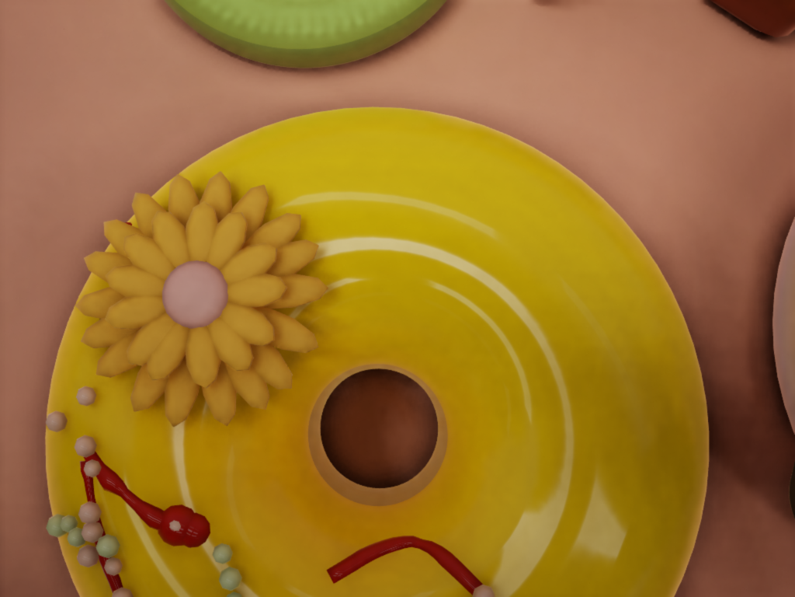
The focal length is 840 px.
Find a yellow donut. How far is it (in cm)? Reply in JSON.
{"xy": [546, 455], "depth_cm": 7.4}
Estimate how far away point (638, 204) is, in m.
0.107
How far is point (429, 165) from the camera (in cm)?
7.6
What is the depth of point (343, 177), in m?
0.076
